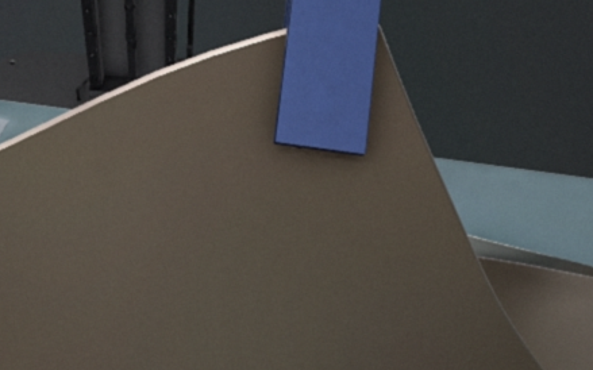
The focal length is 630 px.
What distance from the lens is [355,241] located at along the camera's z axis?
0.18 m

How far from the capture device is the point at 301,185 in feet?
0.60

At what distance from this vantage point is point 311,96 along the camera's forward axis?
18.1cm

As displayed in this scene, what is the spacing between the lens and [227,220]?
0.589 ft

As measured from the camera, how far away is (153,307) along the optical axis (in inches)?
6.89

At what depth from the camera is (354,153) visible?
7.18 inches

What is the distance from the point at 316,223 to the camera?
18.3 centimetres

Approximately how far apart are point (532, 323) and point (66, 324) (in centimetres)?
21.8

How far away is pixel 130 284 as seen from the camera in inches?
6.90

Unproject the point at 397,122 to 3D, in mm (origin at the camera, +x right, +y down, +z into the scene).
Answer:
(31, -19, 190)

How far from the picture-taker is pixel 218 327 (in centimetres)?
17.6

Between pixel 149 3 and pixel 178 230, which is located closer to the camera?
pixel 178 230

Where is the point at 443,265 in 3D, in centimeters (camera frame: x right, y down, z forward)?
(4.3, 2.3, 18.7)

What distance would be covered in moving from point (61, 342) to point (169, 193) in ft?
0.16

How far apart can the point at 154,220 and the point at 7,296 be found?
0.04 m

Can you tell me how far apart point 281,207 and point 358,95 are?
0.04 m

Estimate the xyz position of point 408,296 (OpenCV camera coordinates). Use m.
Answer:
(0.032, 0.032, 0.184)

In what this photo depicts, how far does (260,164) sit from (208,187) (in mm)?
16

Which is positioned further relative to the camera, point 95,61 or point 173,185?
point 95,61
